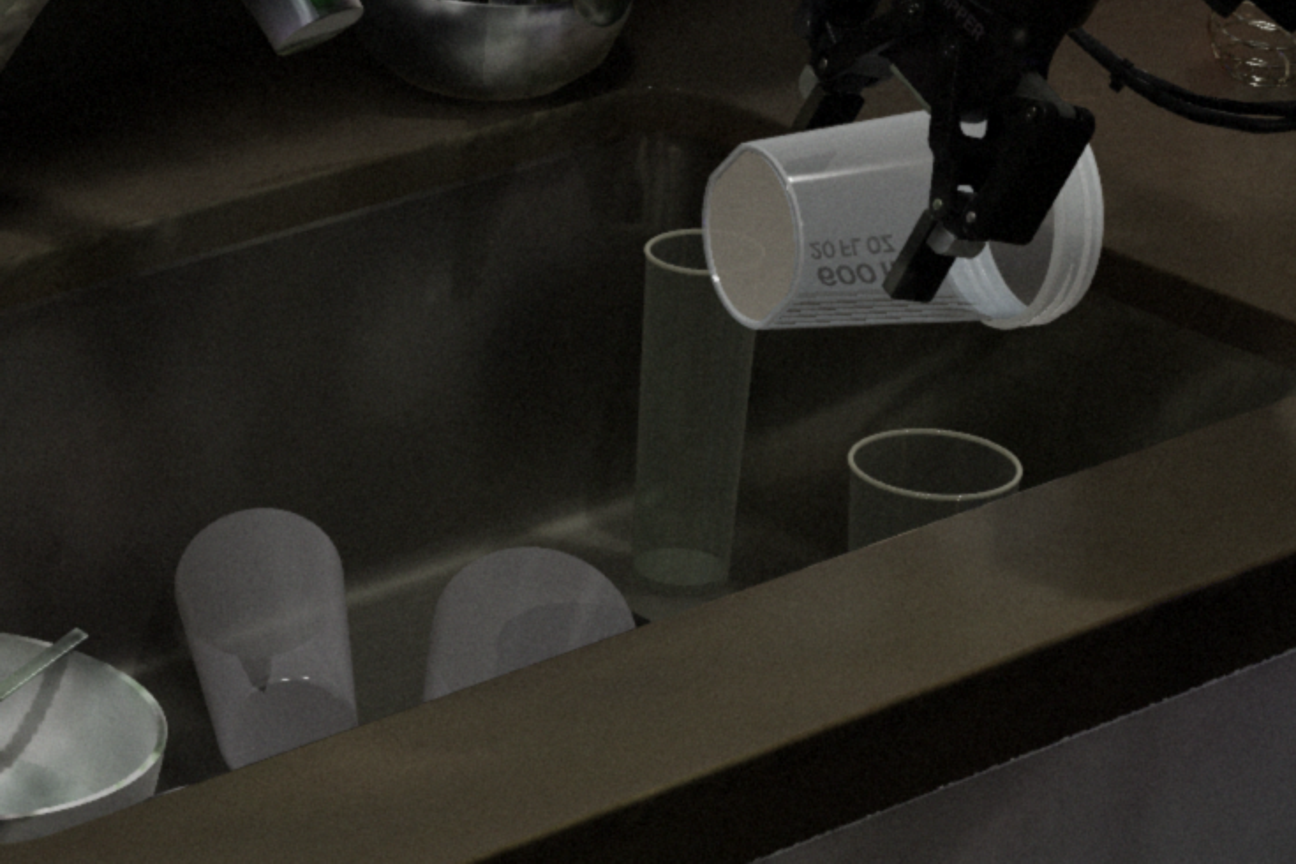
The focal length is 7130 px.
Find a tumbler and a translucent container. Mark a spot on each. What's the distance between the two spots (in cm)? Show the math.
Tumbler: at (688, 506), depth ≈ 295.8 cm
Translucent container: at (265, 591), depth ≈ 279.2 cm
Difference across the image ≈ 16.3 cm
Depth difference = 295.8 - 279.2 = 16.6 cm
Straight-line distance = √(difference across the image² + depth difference²) = √(16.3² + 16.6²) = 23.3 cm
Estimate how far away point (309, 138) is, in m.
2.901
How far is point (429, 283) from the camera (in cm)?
292.4
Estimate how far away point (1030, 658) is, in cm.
247.9
